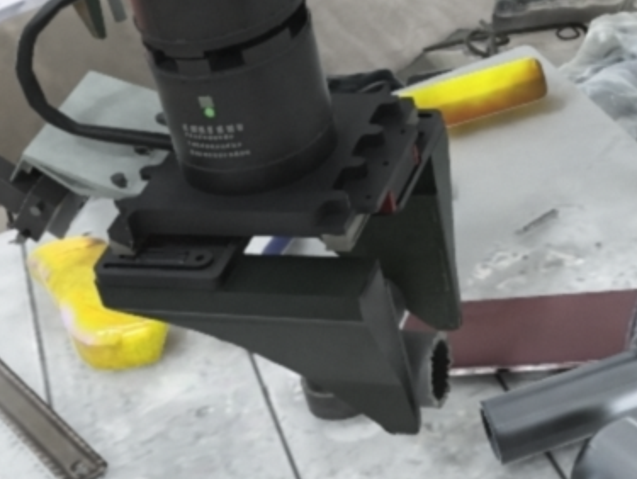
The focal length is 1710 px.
The camera sees the surface at <498, 162> at a depth of 869 millimetres.
The Euclidean distance from the surface at <175, 55> to the surface at <498, 162> measures 346 millimetres.
The distance from the camera to the surface at <527, 284> comes out to 763 millimetres.
Measured from the camera, the surface at <94, 228> is 927 millimetres away.
The estimated distance from the surface at <94, 228> to the surface at <527, 284> is 272 millimetres.
In this photo, of the surface at <175, 55> and the surface at <85, 272>, the more distant one is the surface at <85, 272>.
Relative to the camera, the surface at <276, 89> sits at a depth of 559 millimetres.
From the lens, the surface at <135, 369> is about 789 millimetres away.
